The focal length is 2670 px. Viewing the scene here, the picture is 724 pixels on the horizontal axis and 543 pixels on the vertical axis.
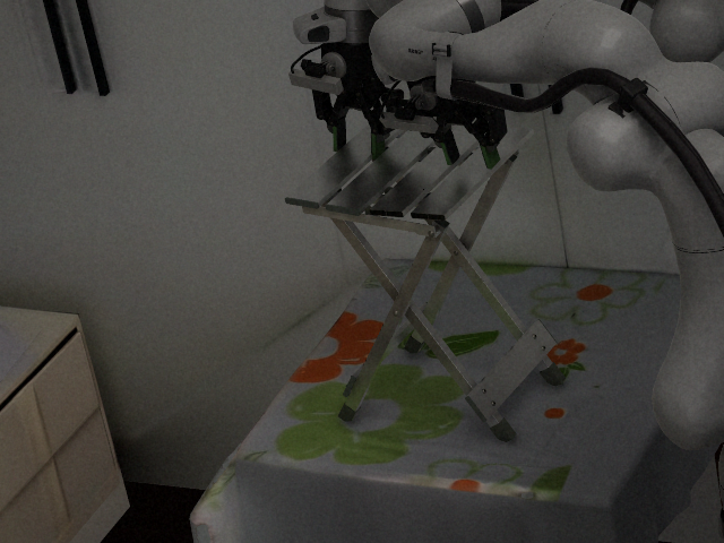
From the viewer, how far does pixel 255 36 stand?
13.834 ft

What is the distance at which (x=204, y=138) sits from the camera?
436.8cm

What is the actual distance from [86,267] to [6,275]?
0.177 m

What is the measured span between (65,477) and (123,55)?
723 mm

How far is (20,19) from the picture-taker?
4.400 metres

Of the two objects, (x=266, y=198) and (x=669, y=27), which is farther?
(x=266, y=198)

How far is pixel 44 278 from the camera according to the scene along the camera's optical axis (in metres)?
4.684

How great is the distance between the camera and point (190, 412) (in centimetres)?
470.3

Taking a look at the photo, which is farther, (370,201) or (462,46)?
(370,201)

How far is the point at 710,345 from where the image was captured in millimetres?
3121

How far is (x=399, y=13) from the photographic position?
133.02 inches

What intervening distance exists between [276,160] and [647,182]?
4.290 ft

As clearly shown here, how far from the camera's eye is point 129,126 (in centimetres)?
442.1

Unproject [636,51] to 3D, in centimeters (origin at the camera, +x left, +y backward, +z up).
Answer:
(-32.2, -313.9, 25.9)

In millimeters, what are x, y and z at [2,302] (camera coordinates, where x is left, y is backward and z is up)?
(640, -4758, -55)

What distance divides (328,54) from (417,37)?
0.389 meters

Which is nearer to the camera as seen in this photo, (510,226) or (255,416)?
(510,226)

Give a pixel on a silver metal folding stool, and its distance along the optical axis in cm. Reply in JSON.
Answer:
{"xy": [322, 189], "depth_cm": 372.0}
